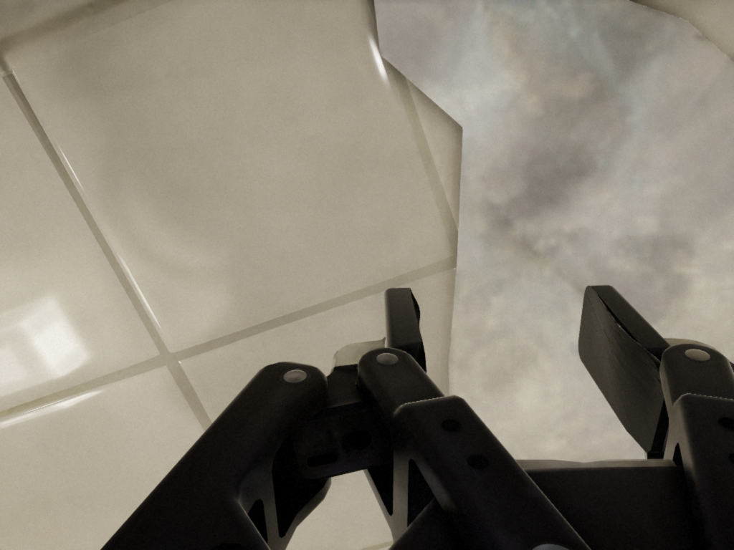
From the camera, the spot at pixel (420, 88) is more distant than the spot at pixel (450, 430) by eighty-six millimetres.
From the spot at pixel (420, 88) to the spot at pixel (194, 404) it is one hundred forty-one millimetres.
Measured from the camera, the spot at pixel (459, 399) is one hundred one millimetres away.
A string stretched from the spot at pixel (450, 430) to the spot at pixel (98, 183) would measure one hundred fifty-five millimetres.
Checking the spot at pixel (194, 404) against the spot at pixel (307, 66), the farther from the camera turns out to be the spot at pixel (194, 404).
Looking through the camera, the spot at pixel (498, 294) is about two hundred seven millimetres away.
